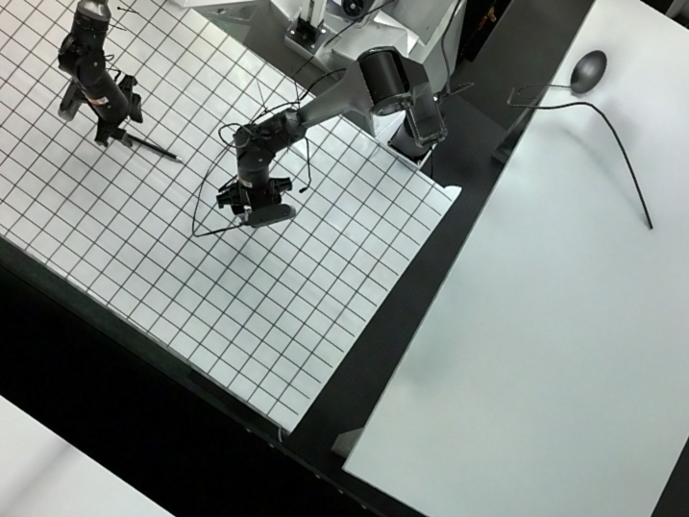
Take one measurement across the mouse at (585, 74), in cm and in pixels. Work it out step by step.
Real size: about 10.6 cm
Endpoints: (574, 92), (602, 51)
Size in the image = sqrt((602 - 574)^2 + (92 - 51)^2) = 50 px
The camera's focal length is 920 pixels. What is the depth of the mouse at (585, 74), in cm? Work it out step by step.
Depth = focal length * real size / size in the image = 920 * 10.6 / 50 = 195.0 cm
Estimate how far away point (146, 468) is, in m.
2.494
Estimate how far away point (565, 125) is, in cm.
194.6
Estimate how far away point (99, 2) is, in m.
1.506
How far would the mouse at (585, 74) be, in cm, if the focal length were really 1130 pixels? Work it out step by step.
Depth = focal length * real size / size in the image = 1130 * 10.6 / 50 = 239.6 cm
